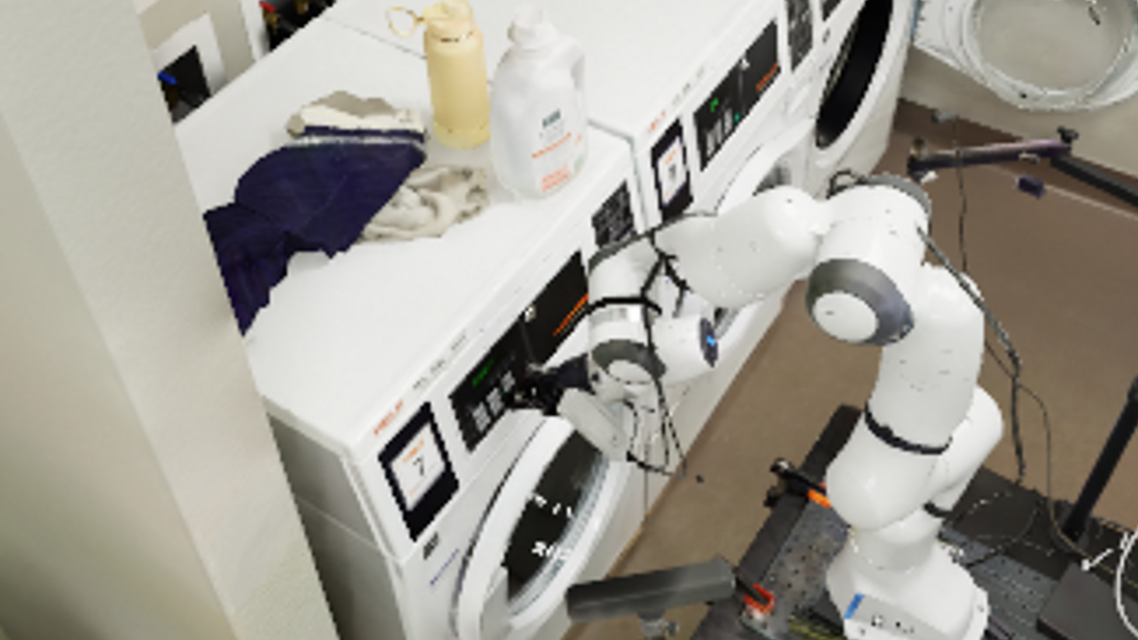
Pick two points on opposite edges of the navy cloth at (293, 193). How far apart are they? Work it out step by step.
Actual span ≈ 18.8 cm
Endpoints: (257, 160), (353, 247)
Span in the image = √((353 - 257)² + (247 - 160)²) = 130 px
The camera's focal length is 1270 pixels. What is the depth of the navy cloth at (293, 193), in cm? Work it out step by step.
Distance = focal length × actual span / span in the image = 1270 × 18.8 / 130 = 183.7 cm
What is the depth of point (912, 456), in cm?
149.5
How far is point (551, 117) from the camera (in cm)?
182.9
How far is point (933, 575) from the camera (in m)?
1.724
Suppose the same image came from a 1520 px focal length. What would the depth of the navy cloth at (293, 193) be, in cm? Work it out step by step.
Distance = focal length × actual span / span in the image = 1520 × 18.8 / 130 = 219.8 cm
